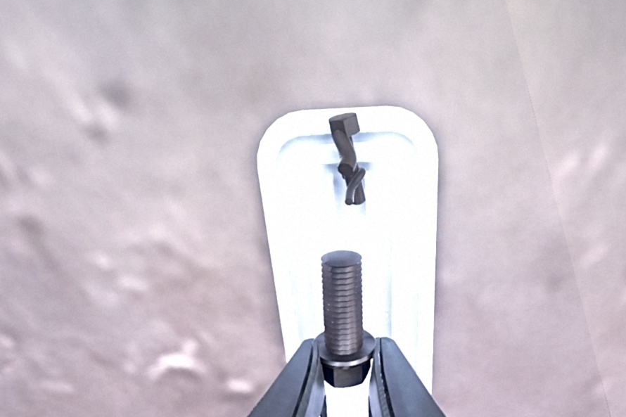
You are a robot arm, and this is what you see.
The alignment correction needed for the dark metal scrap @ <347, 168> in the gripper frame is 0.0 inches to the right and 1.7 inches up.
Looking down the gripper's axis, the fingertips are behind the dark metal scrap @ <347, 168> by 0.3 inches.
